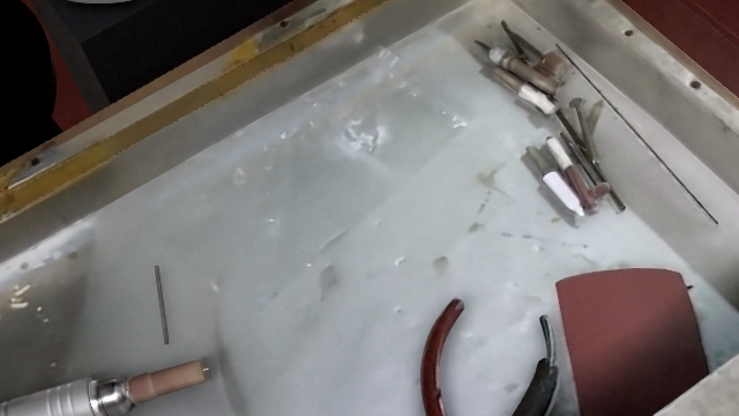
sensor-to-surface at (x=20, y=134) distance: 98.2 centimetres
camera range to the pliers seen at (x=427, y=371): 49.8 centimetres
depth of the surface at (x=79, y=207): 58.0 centimetres
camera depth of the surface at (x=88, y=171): 56.9 centimetres
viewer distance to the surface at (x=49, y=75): 102.0 centimetres
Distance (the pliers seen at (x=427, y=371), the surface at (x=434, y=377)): 0.4 centimetres
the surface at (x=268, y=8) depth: 64.6 centimetres
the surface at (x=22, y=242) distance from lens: 57.4 centimetres
